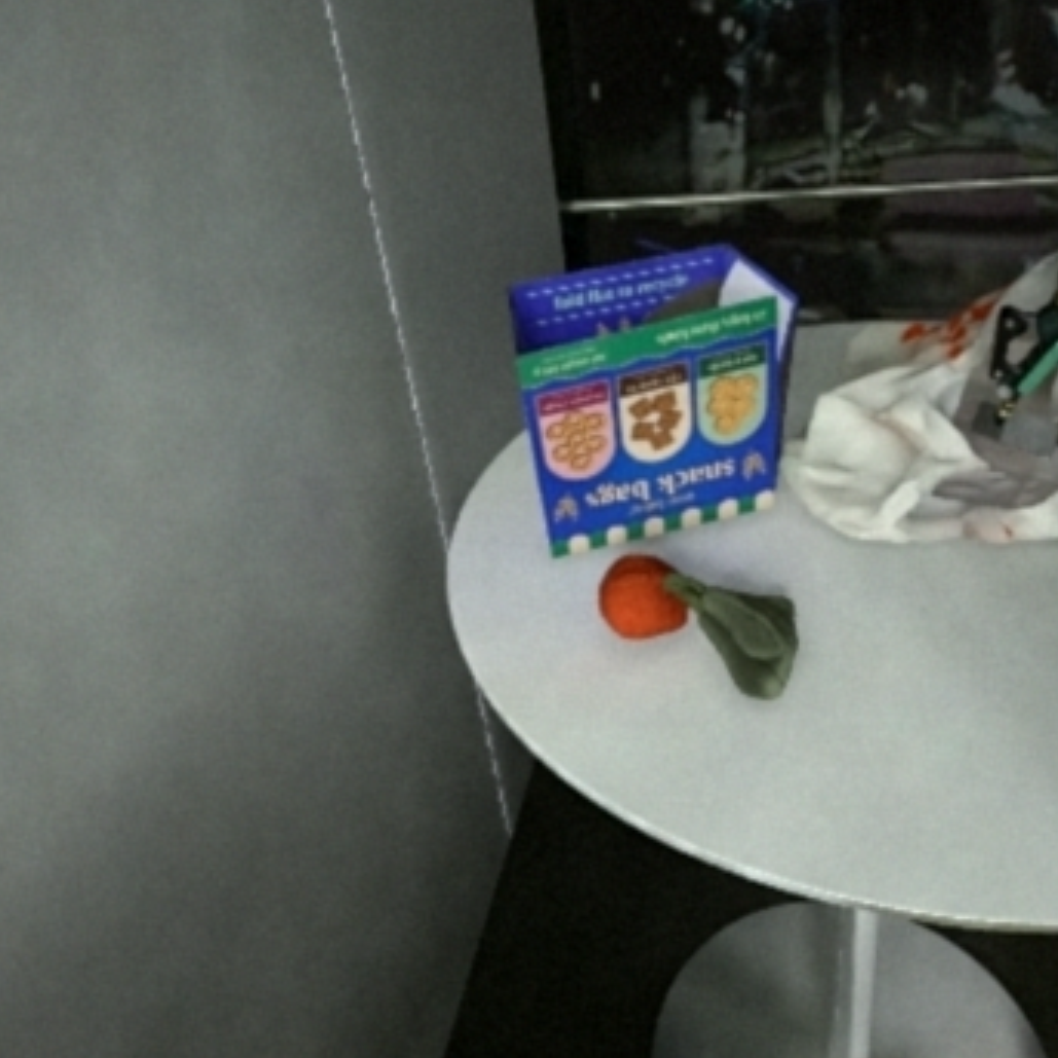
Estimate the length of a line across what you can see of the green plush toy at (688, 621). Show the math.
Actual span: about 17.1 cm
Endpoints: (598, 594), (795, 655)
Span in pixels = sqrt((795 - 598)^2 + (655 - 594)^2) = 206 px
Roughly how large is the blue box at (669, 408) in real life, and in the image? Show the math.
Actual span: about 27.4 cm
Endpoints: (642, 259), (692, 527)
Span in pixels = sqrt((692 - 642)^2 + (527 - 259)^2) = 273 px
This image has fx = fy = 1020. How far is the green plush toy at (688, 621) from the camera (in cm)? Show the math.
Depth = focal length * actual span / span in pixels = 1020 * 17.1 / 206 = 84.7 cm
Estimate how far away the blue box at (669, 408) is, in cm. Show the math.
Depth = focal length * actual span / span in pixels = 1020 * 27.4 / 273 = 102.4 cm
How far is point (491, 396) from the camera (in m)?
1.890
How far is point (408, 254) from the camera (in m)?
1.495
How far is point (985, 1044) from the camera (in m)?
1.607
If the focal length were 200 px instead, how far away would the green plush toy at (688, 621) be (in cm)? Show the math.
Depth = focal length * actual span / span in pixels = 200 * 17.1 / 206 = 16.6 cm
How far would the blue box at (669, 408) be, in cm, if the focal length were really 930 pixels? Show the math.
Depth = focal length * actual span / span in pixels = 930 * 27.4 / 273 = 93.3 cm
